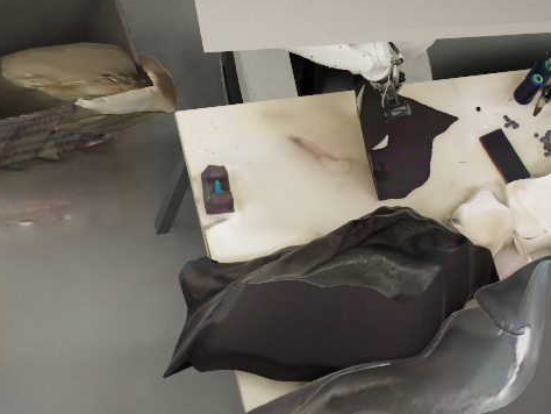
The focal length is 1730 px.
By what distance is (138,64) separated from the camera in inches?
199.95

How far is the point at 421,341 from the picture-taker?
14.296ft

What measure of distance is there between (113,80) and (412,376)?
53.49 inches

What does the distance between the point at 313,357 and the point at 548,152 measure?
3.316ft

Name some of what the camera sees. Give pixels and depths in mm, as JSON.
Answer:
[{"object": "black clothes", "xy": [303, 314], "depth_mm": 4297}]

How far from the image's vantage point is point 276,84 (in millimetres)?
5173

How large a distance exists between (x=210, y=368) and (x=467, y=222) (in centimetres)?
82.2

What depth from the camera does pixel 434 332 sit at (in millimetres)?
4386

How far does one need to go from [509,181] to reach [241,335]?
97.2cm

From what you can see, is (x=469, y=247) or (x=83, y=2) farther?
(x=83, y=2)

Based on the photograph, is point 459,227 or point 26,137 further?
point 26,137

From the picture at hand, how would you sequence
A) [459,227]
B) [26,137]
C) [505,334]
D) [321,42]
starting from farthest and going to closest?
[26,137]
[459,227]
[505,334]
[321,42]

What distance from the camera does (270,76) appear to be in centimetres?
518.1

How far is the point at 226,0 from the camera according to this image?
126.58 inches

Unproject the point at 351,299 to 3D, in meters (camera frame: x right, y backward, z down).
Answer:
(0.190, -4.318, 0.230)

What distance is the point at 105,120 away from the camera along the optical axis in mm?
5067

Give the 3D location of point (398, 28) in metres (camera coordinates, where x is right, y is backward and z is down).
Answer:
(0.231, -3.272, -0.336)

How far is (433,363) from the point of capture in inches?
169.69
